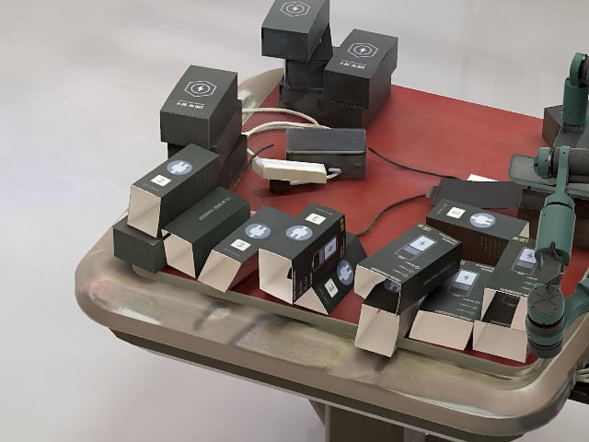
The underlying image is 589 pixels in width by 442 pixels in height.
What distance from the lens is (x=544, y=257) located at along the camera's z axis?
352.7 centimetres

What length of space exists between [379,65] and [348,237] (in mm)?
518

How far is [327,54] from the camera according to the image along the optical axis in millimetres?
4507

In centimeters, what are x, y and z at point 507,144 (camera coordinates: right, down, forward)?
(44.5, -16.1, 449.7)

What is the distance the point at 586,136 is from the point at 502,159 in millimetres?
340

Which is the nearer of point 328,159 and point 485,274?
point 485,274

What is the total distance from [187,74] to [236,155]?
19.5 cm

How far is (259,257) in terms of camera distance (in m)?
3.926

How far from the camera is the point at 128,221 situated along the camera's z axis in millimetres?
4116

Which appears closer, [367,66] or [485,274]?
[485,274]

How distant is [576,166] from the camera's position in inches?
142.77

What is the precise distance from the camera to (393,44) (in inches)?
178.98

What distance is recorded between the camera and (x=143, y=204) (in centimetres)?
413.0

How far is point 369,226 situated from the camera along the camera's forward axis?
4.236 m

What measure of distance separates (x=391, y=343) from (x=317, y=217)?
271mm

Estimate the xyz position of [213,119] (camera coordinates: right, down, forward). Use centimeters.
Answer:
(-15.7, -19.8, 419.7)
